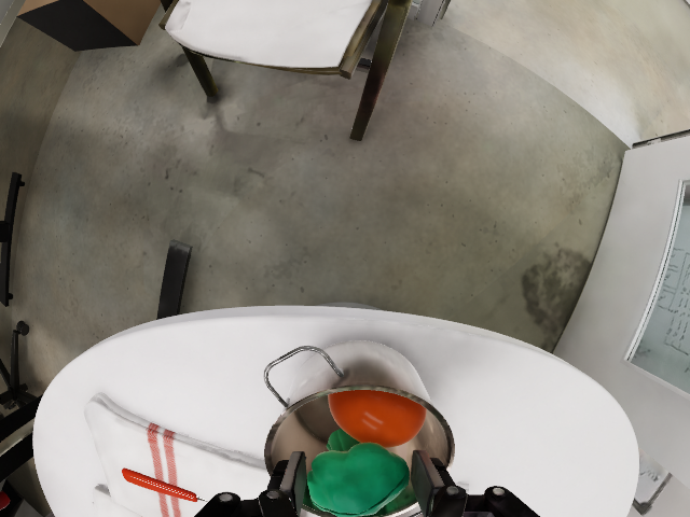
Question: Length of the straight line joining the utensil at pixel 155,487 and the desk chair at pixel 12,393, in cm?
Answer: About 159.8 cm

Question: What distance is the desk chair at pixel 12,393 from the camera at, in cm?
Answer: About 82.3 cm

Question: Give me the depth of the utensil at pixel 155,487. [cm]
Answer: About 20.1 cm

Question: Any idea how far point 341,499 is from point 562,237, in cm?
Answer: About 105.9 cm

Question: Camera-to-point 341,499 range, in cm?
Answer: About 12.2 cm

